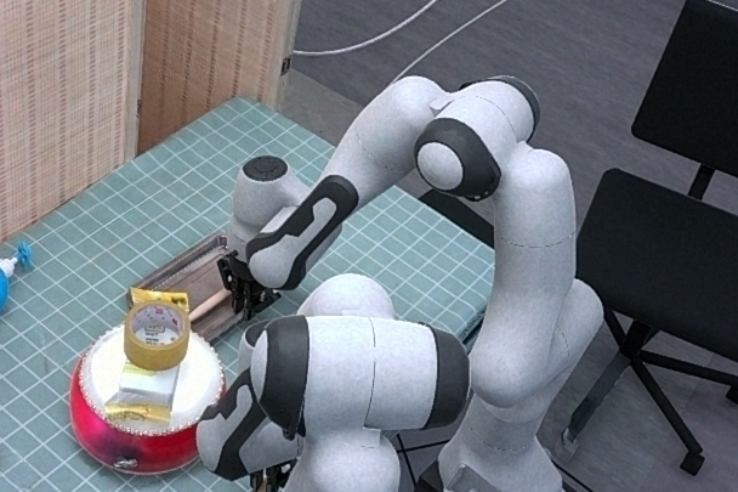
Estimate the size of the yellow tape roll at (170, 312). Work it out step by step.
Physical size: about 10.7 cm
Edges: (154, 371), (159, 300)
Apparent size = sqrt((159 - 154)^2 + (371 - 300)^2) = 71 px
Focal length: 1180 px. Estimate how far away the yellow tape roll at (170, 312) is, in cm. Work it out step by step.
Depth = focal length * physical size / apparent size = 1180 * 10.7 / 71 = 177.8 cm
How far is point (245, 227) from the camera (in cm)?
186.4
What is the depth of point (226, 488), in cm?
181.6
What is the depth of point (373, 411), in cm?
113.2
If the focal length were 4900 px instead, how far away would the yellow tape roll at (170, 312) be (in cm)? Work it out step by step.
Depth = focal length * physical size / apparent size = 4900 * 10.7 / 71 = 738.5 cm
